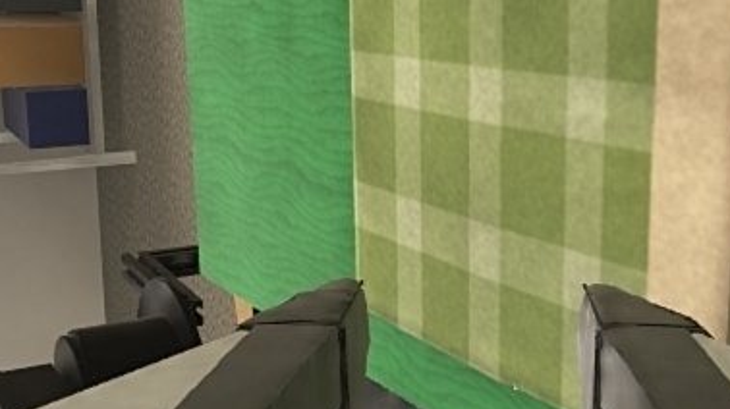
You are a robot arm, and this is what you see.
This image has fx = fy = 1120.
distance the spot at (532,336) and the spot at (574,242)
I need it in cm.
about 3.2 cm
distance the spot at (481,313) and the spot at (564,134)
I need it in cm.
about 6.1 cm
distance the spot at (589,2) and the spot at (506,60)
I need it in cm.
about 3.4 cm
